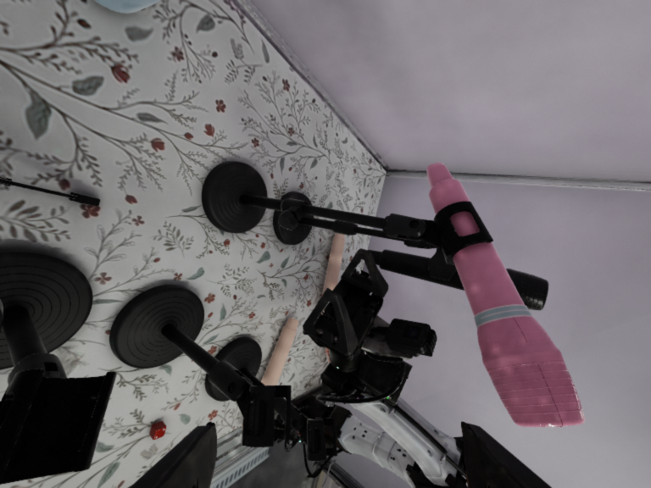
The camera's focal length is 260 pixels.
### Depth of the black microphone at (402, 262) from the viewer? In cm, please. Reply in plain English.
The camera sees the black microphone at (402, 262) at a depth of 37.5 cm.

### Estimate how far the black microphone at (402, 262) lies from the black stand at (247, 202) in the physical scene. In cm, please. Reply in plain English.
Measured in 3D, the distance from the black stand at (247, 202) to the black microphone at (402, 262) is 24.9 cm.

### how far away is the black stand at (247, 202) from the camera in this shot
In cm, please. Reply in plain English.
From the lens, the black stand at (247, 202) is about 38.9 cm away.

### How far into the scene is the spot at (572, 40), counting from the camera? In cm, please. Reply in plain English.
The camera is separated from the spot at (572, 40) by 32.4 cm.

